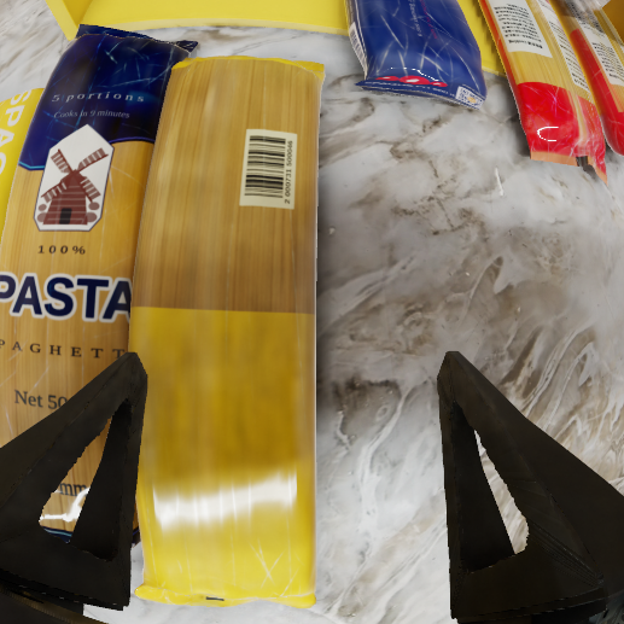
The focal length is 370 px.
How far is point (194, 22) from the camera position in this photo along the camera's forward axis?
0.17 metres

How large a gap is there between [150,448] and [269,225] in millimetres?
105

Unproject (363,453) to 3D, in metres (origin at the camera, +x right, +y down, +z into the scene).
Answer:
(0.026, 0.070, 0.170)

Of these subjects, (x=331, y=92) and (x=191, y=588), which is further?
(x=331, y=92)

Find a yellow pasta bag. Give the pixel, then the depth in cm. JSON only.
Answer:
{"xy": [245, 116], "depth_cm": 14.8}

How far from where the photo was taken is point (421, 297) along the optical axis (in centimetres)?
17.9

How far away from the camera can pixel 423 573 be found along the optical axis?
0.17 m

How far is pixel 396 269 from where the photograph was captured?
0.583 feet

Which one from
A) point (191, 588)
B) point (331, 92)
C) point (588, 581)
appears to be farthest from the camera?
point (331, 92)

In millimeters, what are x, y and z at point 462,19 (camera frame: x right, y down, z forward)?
(90, -175, 157)

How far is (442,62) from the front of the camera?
147 mm

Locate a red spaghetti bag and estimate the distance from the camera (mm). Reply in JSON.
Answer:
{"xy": [542, 109], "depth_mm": 170}

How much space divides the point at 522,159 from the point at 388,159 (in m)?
0.10

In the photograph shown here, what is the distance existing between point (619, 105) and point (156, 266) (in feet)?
1.09

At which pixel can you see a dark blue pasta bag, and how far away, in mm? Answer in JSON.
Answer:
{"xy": [436, 51], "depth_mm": 146}

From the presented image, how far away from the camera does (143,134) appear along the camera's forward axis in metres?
0.14

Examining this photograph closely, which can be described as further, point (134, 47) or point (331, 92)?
point (331, 92)

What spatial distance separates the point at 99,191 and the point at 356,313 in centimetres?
13.1

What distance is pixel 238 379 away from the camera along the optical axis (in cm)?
14.1

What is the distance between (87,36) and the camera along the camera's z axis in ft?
0.43
